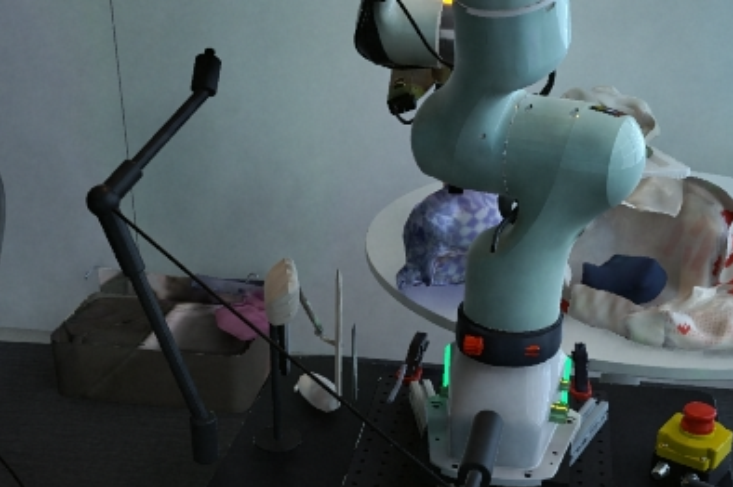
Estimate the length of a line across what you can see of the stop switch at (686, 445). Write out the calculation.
True span ≈ 9.1 cm
Edges: (657, 437), (730, 457)
Span in the image = √((730 - 657)² + (457 - 437)²) = 76 px
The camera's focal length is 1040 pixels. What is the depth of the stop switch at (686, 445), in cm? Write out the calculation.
Depth = focal length × true span / span in the image = 1040 × 9.1 / 76 = 124.5 cm
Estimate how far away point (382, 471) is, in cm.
122.2
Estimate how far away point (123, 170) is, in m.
1.110
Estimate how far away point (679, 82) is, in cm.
258.9
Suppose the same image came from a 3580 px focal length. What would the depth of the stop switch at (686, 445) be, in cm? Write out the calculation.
Depth = focal length × true span / span in the image = 3580 × 9.1 / 76 = 428.7 cm
